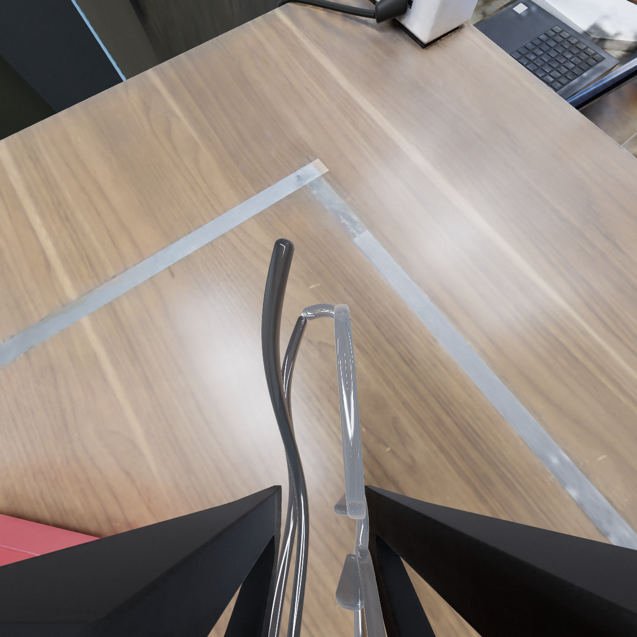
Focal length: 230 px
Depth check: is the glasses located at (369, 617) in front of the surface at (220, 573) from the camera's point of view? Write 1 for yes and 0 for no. 0
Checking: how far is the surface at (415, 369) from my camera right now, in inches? 7.6
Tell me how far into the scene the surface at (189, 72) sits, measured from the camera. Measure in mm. 266
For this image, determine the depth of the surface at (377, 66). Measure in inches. 10.8
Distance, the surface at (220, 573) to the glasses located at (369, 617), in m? 0.047
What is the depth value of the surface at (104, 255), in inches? 8.2
